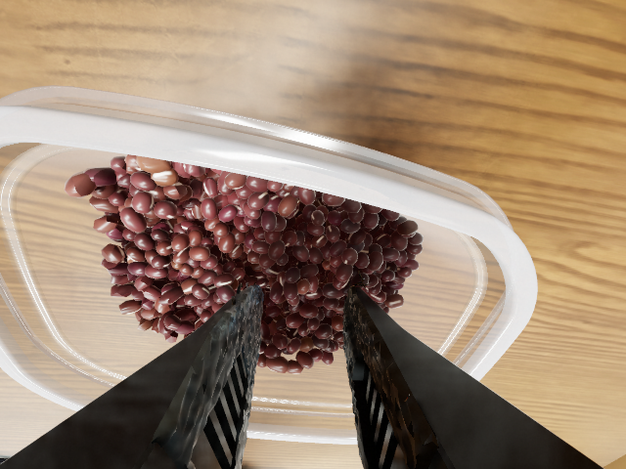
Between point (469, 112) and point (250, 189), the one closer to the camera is point (250, 189).
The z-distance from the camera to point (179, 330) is 10.9 centimeters.
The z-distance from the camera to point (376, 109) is 10.9 centimeters.
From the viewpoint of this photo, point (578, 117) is 11.1 centimeters away.
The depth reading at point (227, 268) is 11.0 centimeters.
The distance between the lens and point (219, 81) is 10.3 centimeters.
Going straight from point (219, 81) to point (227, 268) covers 8.4 centimeters.
